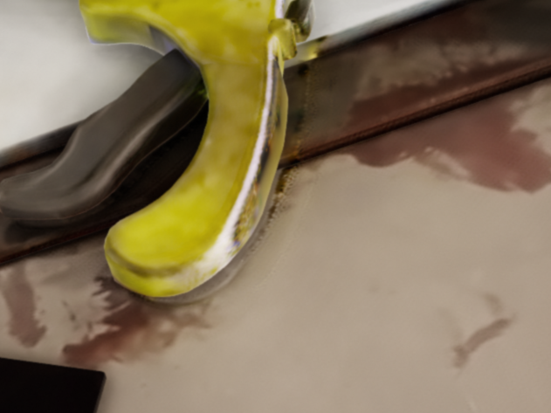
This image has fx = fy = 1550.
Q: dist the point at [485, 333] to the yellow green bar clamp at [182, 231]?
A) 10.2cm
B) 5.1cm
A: A
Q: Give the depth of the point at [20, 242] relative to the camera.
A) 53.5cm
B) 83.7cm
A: A
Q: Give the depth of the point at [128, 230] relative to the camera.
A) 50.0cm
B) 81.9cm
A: A
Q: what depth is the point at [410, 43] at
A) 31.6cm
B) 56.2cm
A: B
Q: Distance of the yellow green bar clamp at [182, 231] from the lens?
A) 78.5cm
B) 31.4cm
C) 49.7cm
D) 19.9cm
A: C
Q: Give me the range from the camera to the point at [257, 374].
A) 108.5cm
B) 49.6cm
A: B
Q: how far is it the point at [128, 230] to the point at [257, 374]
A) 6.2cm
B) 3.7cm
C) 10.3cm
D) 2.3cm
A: A
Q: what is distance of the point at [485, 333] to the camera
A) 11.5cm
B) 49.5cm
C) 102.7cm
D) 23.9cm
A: B
